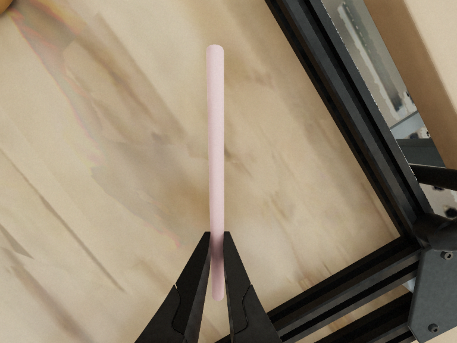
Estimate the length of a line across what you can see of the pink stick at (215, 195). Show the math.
Physical size ≈ 14.1 cm
Edges: (215, 44), (216, 300)
Size in the image = sqrt((216 - 215)^2 + (300 - 44)^2) = 256 px
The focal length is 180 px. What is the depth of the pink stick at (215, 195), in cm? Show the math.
Depth = focal length * physical size / size in the image = 180 * 14.1 / 256 = 9.9 cm
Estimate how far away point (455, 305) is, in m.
0.14
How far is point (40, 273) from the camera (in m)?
0.17
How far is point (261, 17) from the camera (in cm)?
13.2
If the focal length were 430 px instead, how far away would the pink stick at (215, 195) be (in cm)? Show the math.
Depth = focal length * physical size / size in the image = 430 * 14.1 / 256 = 23.7 cm
